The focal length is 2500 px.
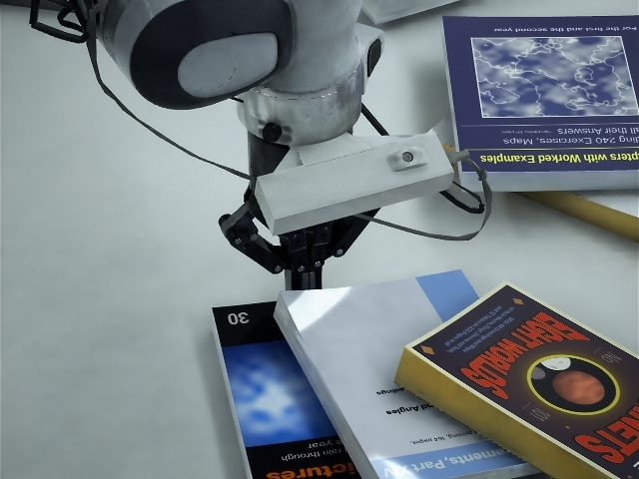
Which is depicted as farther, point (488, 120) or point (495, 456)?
point (488, 120)

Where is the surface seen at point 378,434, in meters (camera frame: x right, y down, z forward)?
(0.040, 0.133, 1.702)

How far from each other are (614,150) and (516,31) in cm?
18.6

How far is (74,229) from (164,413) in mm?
230

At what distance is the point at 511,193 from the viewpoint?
6.449ft

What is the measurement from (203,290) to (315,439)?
0.672 ft

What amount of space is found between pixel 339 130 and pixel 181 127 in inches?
13.88

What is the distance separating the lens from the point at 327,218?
5.555ft

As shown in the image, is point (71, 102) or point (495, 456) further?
point (71, 102)

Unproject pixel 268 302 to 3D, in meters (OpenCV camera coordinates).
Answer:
(-0.038, 0.047, 1.846)

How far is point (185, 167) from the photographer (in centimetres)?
201.0

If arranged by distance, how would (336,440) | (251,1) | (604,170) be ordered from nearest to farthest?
(251,1) → (336,440) → (604,170)

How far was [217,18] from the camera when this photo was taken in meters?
1.611

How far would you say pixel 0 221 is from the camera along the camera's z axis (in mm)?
1965

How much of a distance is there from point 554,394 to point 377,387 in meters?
0.124

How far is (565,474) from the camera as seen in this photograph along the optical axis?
167.2 centimetres

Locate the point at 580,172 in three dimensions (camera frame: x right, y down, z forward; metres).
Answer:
(0.200, -0.052, 1.909)

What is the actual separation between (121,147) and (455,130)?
27.8cm

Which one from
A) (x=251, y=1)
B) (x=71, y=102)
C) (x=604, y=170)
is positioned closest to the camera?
(x=251, y=1)

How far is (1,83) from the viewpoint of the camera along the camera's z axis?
2.112 metres

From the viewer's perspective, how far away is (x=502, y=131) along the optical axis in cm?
195.3

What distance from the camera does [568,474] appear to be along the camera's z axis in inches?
65.79

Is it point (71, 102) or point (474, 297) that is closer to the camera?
point (474, 297)
